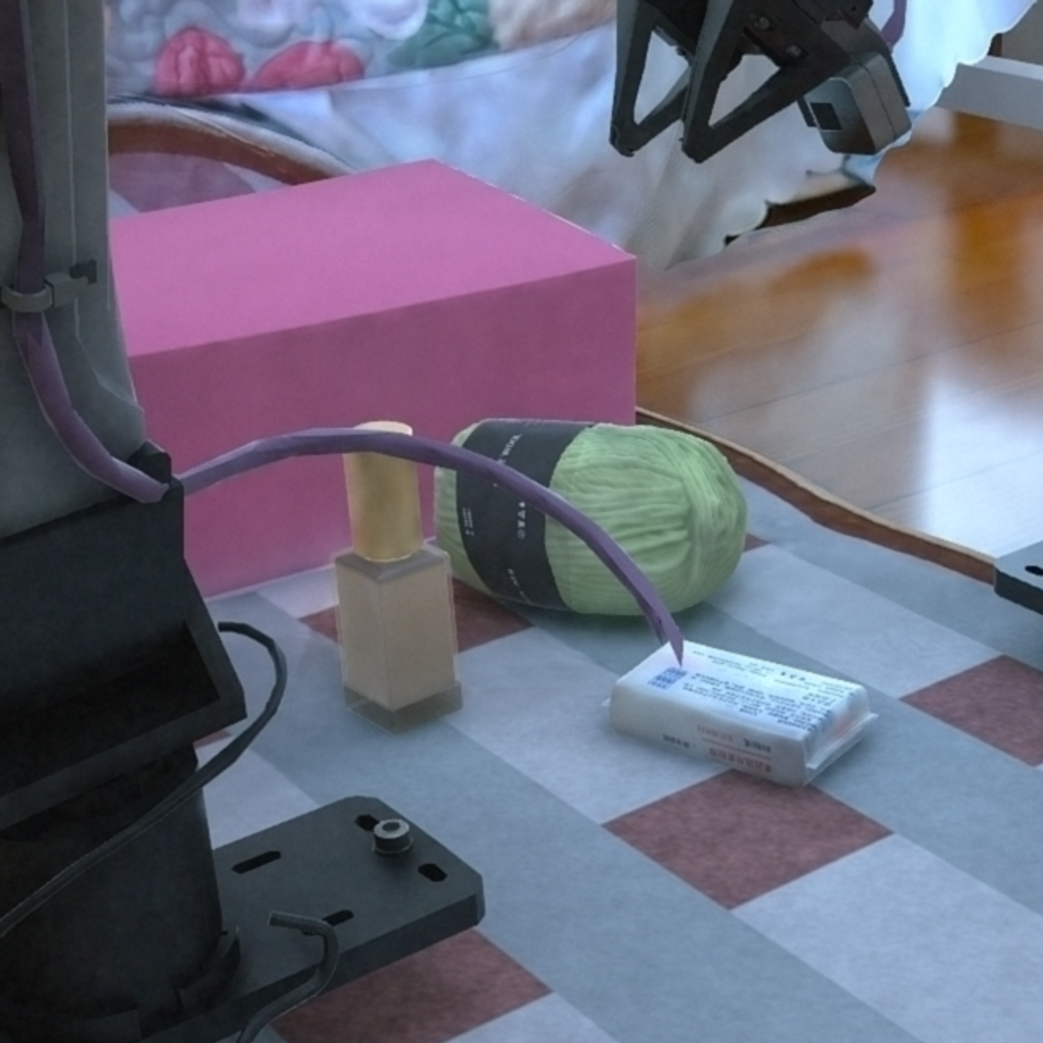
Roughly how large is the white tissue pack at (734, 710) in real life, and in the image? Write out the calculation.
True size ≈ 8.4 cm
Edge pixels: (620, 680), (854, 743)
Size in the image = √((854 - 620)² + (743 - 680)²) = 242 px
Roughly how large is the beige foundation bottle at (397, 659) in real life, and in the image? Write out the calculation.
True size ≈ 6.4 cm
Edge pixels: (389, 561), (404, 732)
Size in the image = √((404 - 389)² + (732 - 561)²) = 172 px
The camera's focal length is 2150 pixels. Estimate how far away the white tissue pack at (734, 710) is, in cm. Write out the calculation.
Distance from the camera = focal length × true size / size in the image = 2150 × 8.4 / 242 = 74.6 cm
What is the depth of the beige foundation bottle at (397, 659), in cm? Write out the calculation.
Distance from the camera = focal length × true size / size in the image = 2150 × 6.4 / 172 = 80.0 cm
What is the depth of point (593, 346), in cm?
92.6
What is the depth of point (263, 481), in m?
0.870
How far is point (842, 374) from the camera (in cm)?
111.3
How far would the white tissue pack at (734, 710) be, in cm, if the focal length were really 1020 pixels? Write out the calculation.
Distance from the camera = focal length × true size / size in the image = 1020 × 8.4 / 242 = 35.4 cm
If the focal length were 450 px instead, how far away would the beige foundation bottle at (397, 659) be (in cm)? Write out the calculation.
Distance from the camera = focal length × true size / size in the image = 450 × 6.4 / 172 = 16.7 cm
